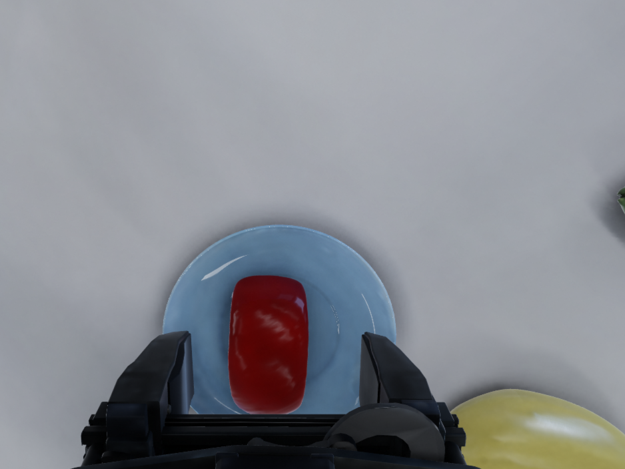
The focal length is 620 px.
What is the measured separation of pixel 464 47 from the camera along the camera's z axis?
0.239m

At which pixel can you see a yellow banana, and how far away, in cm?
(540, 430), 24.3 cm

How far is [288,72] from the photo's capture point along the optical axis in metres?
0.237

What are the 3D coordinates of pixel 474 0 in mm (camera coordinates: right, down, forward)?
(60, -87, 235)

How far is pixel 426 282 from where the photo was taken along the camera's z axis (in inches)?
10.18

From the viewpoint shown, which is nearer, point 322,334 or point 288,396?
point 288,396

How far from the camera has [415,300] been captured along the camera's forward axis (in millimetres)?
260

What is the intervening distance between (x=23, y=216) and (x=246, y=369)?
0.109 metres

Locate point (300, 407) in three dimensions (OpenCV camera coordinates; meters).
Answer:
(-0.005, 0.073, 0.264)

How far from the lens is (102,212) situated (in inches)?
9.60

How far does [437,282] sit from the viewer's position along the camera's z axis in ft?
0.849

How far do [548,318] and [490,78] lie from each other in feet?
0.333

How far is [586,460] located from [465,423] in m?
0.046

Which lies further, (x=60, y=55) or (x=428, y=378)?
(x=428, y=378)

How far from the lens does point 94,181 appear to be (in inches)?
9.49

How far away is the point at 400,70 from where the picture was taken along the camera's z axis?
0.784ft

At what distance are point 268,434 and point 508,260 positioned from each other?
0.458 ft
